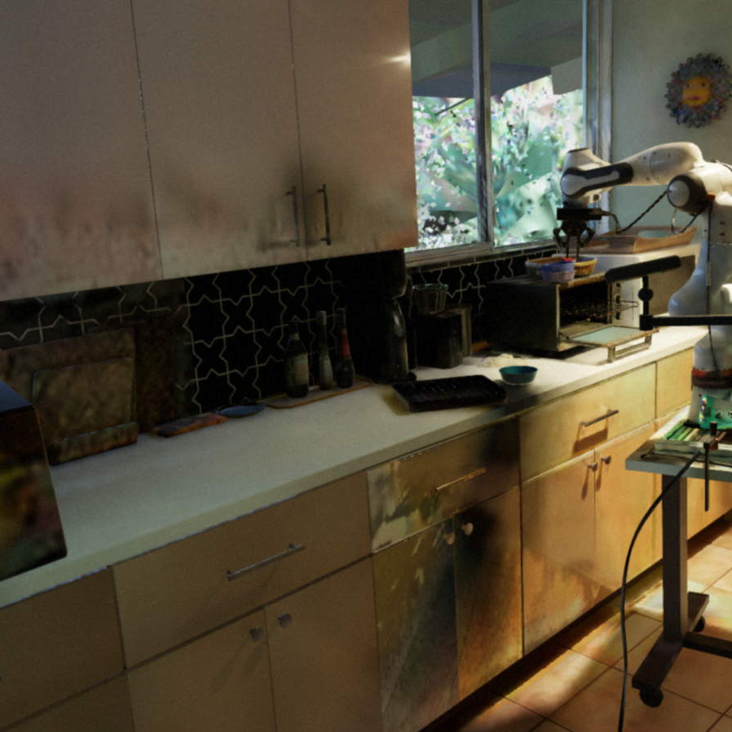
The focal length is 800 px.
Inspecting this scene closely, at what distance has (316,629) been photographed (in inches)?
71.90

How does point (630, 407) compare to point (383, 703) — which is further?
point (630, 407)

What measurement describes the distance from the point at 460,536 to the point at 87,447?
3.277 ft

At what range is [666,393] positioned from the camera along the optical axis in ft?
9.511

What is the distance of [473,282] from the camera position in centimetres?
309.6

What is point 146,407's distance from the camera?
2.154m

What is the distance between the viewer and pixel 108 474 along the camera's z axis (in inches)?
72.38

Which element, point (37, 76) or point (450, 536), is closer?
point (37, 76)

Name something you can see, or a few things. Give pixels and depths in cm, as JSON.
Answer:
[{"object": "toaster oven", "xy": [519, 309], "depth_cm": 283.3}, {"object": "mottled brown board stand", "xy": [108, 435], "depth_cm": 201.0}, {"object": "wooden drawer", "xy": [561, 424], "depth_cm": 244.4}, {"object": "coffee grinder", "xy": [436, 330], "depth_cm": 270.6}]

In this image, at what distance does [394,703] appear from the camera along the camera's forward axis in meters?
2.047

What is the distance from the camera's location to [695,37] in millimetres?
3335

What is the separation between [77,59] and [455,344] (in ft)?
4.975

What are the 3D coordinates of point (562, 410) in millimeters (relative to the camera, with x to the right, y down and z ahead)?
(595, 135, 2442)

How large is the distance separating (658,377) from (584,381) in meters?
0.488

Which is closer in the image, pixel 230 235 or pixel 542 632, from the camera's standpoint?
pixel 230 235

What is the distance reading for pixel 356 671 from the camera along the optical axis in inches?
76.19

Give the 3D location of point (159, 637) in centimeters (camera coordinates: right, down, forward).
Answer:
(-40.0, 52.6, 153.5)

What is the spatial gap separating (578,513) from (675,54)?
80.77 inches
